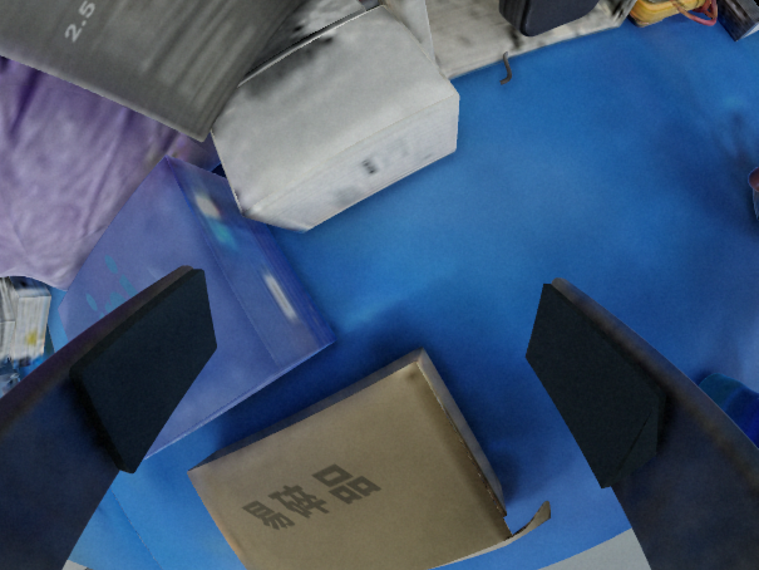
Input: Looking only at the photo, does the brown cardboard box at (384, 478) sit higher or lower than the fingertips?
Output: Lower
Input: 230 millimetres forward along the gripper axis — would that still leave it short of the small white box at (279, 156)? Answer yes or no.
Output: No
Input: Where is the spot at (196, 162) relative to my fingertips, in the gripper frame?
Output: 150 millimetres left / 39 millimetres up / 206 millimetres forward
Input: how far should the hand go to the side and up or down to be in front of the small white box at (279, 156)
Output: 54 millimetres left / 36 millimetres up
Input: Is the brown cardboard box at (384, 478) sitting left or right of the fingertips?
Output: Right
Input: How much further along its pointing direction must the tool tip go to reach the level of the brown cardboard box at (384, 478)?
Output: 78 millimetres
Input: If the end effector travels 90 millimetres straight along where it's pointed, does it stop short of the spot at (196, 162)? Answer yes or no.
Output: Yes
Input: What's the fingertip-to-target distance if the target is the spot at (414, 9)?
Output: 187 millimetres
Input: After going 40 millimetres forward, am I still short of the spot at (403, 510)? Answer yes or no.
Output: Yes
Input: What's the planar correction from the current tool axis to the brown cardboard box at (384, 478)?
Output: 12 millimetres right / 166 millimetres down
